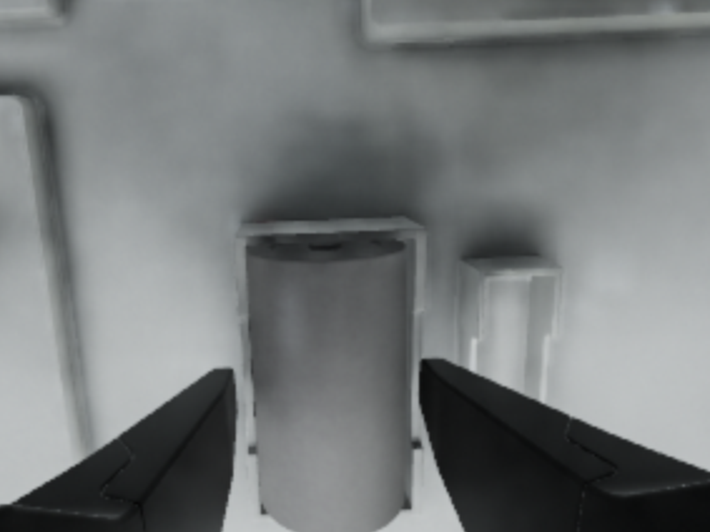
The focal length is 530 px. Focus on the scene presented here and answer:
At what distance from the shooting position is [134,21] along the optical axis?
0.111m

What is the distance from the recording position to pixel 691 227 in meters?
0.137

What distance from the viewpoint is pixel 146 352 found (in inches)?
4.96

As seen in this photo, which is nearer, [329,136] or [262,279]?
[262,279]

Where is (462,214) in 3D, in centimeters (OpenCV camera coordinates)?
(2.4, -1.2, 12.9)

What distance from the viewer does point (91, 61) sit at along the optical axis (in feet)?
0.365

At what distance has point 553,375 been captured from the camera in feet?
0.461

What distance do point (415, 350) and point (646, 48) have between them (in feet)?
0.275

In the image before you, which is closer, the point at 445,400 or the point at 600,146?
the point at 445,400

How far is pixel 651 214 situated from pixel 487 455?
0.084 metres

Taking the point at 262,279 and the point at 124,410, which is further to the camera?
the point at 124,410

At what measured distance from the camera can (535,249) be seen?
5.25 inches

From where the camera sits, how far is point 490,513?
8.0 cm

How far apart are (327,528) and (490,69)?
0.104 m

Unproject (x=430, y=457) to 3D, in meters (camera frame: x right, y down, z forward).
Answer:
(0.019, 0.050, 0.141)

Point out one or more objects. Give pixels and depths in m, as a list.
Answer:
- large grey cylinder (324, 425): 0.100 m

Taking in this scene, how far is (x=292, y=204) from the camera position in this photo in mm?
124

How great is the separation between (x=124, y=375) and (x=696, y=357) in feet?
0.470
